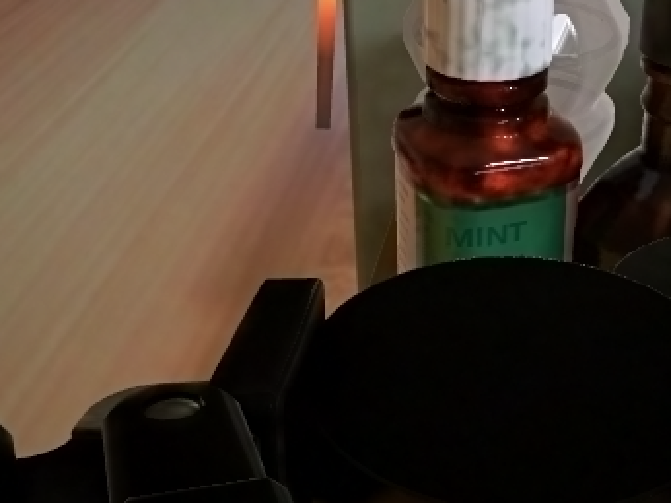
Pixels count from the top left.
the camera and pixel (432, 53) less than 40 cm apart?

Yes

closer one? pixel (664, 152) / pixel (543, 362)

pixel (543, 362)

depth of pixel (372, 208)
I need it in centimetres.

40.6

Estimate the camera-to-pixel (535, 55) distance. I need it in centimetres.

24.8

